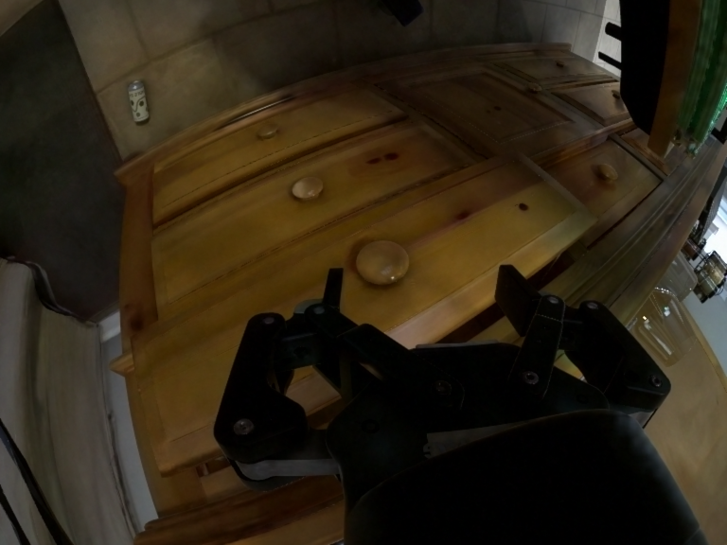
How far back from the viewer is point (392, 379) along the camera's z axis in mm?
80

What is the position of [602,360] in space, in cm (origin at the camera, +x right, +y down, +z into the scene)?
(9.3, 3.4, 9.6)

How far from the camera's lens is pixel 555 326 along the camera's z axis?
0.093m

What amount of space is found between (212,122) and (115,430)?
0.948m

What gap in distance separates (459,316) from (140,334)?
314 millimetres

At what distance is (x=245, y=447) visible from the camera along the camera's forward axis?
2.49 inches

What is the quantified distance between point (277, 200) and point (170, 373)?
0.951 feet

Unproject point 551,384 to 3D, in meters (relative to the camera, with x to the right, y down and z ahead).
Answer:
(0.056, 0.033, 0.079)

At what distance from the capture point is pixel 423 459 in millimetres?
62

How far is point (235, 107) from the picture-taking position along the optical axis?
64.7cm

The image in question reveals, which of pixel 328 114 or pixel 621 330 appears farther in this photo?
pixel 328 114

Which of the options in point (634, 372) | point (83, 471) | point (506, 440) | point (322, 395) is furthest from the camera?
point (83, 471)

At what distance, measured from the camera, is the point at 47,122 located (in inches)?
16.44

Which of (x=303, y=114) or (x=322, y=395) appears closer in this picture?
(x=322, y=395)

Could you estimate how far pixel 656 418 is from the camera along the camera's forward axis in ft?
1.628

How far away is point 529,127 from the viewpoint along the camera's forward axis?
558mm

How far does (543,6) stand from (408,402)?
58.99 inches
